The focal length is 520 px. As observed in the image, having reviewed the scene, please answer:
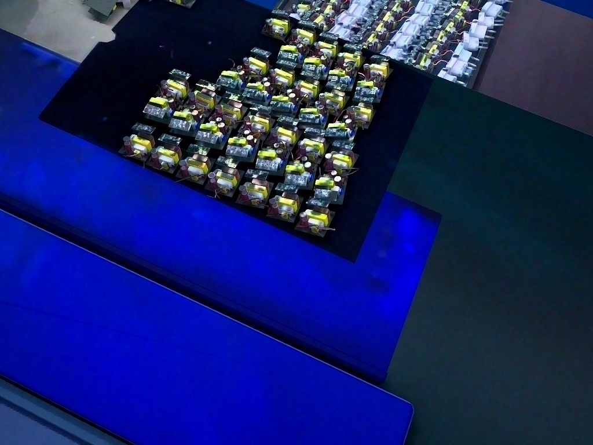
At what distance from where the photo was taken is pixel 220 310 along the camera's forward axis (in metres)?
0.661

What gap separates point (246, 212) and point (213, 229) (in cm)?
5.2

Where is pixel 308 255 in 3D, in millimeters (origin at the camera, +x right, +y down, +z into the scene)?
(17, 44, 708)

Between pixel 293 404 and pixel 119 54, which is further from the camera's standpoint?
pixel 119 54

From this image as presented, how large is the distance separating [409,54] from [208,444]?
2.425 feet

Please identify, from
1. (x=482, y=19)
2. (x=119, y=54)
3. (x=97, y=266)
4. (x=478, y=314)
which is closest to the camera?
(x=97, y=266)

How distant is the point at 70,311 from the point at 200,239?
0.183 metres

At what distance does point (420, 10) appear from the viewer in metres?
1.031

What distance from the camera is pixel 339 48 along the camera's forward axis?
890mm

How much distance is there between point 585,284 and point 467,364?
8.55 inches

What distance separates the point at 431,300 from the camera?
0.693m

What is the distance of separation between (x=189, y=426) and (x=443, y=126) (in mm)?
582

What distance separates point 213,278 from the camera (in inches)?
26.76

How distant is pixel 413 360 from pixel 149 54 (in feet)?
2.048

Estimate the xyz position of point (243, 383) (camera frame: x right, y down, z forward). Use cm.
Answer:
(-6.0, 18.3, 59.3)

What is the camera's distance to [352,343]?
2.149 feet

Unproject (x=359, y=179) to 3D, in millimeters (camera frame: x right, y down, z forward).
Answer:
(93, -64, 773)

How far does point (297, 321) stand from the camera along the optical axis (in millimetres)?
662

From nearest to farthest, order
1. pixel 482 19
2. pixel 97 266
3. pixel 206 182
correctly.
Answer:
pixel 97 266, pixel 206 182, pixel 482 19

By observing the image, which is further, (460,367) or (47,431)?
(460,367)

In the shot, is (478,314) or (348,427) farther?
(478,314)

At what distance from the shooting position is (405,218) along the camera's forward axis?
74.9 centimetres

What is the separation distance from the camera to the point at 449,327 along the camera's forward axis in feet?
2.223
